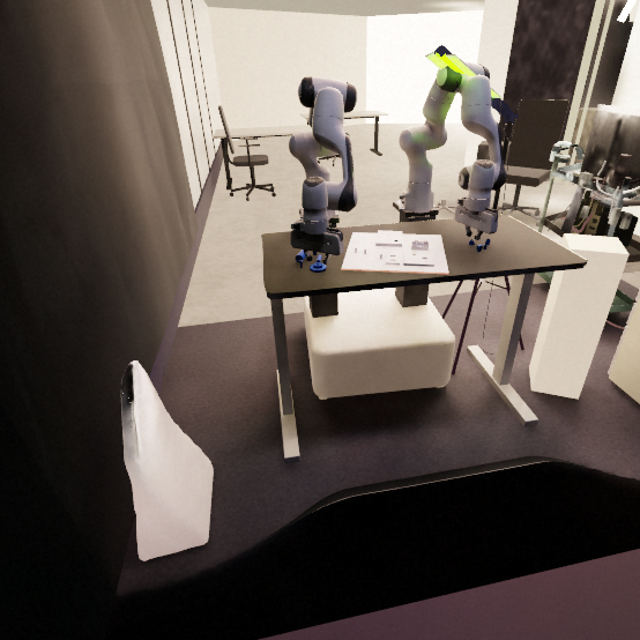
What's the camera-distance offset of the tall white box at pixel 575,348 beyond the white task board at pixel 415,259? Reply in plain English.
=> 0.41 metres, approximately.
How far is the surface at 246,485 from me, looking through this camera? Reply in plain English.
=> 1.76 metres, roughly.
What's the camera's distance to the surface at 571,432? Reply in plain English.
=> 1.92 metres or so.
